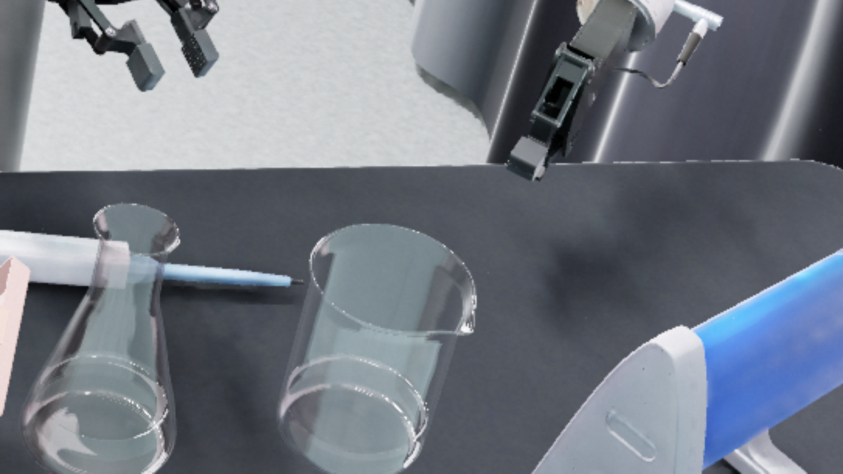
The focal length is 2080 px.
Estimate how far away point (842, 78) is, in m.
1.935
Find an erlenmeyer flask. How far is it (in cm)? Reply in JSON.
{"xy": [93, 407], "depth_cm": 109.5}
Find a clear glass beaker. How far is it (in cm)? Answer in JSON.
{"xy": [360, 386], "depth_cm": 113.0}
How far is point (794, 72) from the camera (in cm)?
210.2
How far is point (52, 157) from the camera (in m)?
2.578
